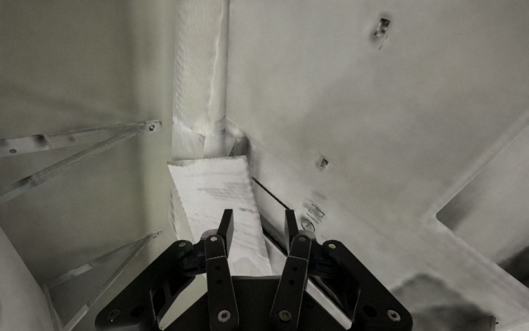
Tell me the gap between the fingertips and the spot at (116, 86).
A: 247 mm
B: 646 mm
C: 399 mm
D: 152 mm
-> C: 399 mm
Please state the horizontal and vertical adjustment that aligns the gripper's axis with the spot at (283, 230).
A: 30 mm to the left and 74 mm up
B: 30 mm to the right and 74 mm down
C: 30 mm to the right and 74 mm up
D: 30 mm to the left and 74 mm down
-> B: 30 mm to the right and 74 mm down
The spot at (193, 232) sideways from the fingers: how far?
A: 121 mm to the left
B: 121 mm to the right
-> A: 121 mm to the left
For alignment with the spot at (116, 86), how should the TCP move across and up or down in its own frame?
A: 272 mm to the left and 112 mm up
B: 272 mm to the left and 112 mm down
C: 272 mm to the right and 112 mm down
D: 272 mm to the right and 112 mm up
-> A: 272 mm to the left and 112 mm up
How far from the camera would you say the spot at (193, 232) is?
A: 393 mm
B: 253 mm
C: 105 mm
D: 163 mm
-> A: 393 mm
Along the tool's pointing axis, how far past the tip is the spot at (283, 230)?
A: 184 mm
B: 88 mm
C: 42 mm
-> B: 88 mm
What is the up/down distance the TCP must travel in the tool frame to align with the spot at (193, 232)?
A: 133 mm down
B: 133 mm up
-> A: 133 mm down
